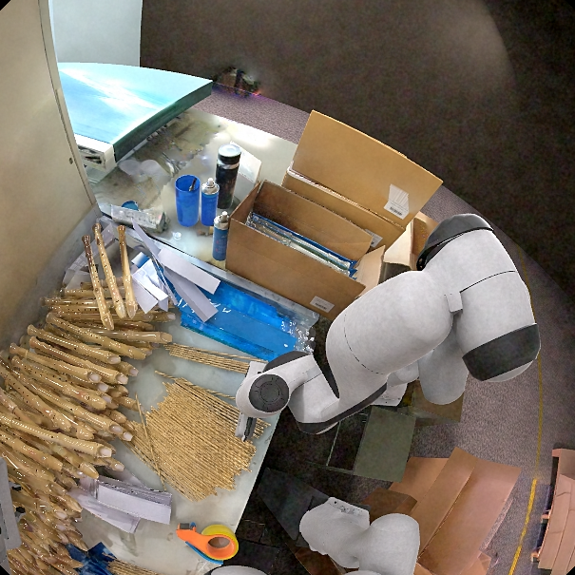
Ranking the tan recorder seen at (133, 350) and the surface at (332, 340) by depth, the farther comes out as the tan recorder seen at (133, 350).
The distance separating the flat white strip seen at (207, 285) and the surface at (291, 220) is roughly 0.309 m.
Between the large carton seen at (372, 175) and the long blue packet seen at (349, 262), the one that lies farther from the camera is the long blue packet.
As for the surface at (69, 277) and the orange tape dispenser seen at (190, 537), the farther away is the surface at (69, 277).
The depth of the surface at (291, 220) is 0.803 m.
Depth comparison of the flat white strip seen at (207, 285) and the surface at (243, 532): the farther is the surface at (243, 532).
Between the surface at (408, 210) and the surface at (210, 220), the greater distance from the camera belongs to the surface at (210, 220).
The surface at (77, 100) lies at roughly 0.727 m from the camera.
